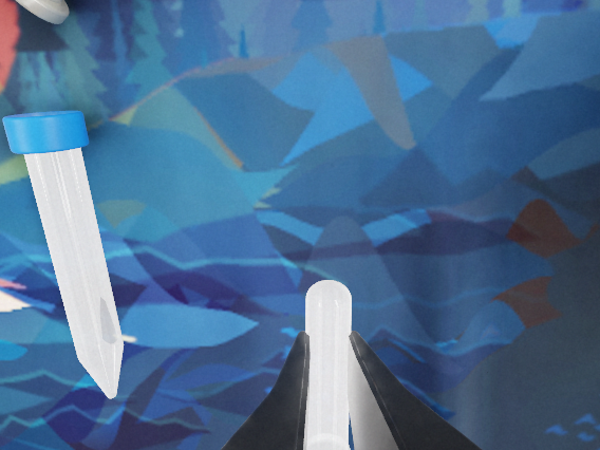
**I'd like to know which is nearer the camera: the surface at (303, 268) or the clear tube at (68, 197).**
Going with the clear tube at (68, 197).

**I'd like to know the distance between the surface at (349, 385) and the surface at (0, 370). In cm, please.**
Straight line: 15.6 cm.

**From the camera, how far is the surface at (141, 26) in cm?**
About 13.5 cm from the camera.

